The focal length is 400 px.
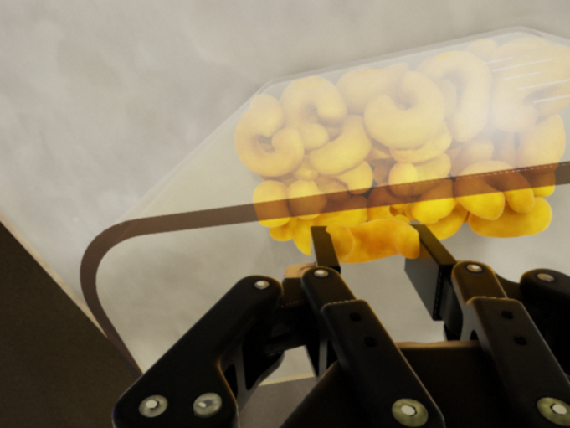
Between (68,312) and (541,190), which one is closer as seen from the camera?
(541,190)

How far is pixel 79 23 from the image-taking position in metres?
0.219

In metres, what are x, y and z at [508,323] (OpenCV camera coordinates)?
(0.051, 0.025, 0.091)

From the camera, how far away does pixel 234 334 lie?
0.099 meters

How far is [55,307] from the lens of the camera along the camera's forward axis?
1.575 metres

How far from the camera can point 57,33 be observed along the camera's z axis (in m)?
0.224

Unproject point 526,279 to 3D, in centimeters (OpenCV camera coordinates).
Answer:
(7.1, 1.9, 11.8)

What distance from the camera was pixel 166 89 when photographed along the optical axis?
9.02 inches

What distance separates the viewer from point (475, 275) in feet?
0.391

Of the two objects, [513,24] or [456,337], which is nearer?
[456,337]

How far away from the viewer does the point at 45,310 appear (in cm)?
159.5

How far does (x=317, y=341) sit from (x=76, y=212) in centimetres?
23.2

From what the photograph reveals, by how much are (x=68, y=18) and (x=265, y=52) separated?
0.108m

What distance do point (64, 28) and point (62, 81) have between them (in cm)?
3.0

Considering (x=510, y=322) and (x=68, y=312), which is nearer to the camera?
(x=510, y=322)

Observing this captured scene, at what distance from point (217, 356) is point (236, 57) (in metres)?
0.167

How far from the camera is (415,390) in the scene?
0.073 meters
